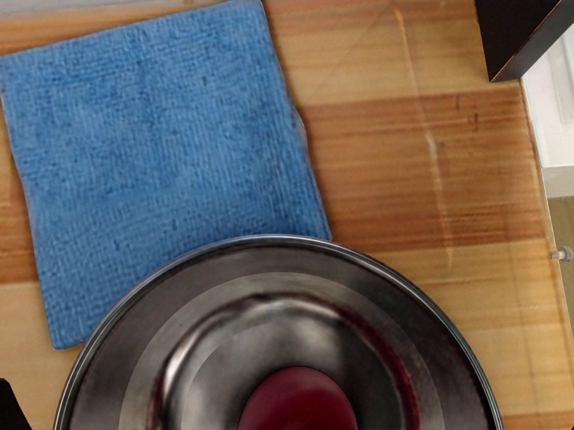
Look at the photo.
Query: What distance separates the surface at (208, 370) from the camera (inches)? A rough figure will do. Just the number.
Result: 7
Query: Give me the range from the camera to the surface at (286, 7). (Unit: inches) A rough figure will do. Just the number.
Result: 8
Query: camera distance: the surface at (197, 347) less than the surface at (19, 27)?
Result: yes
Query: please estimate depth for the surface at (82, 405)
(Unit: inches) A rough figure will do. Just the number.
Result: 5
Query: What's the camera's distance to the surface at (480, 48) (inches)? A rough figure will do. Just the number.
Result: 8
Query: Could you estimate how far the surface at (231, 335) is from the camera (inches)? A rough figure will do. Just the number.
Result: 7
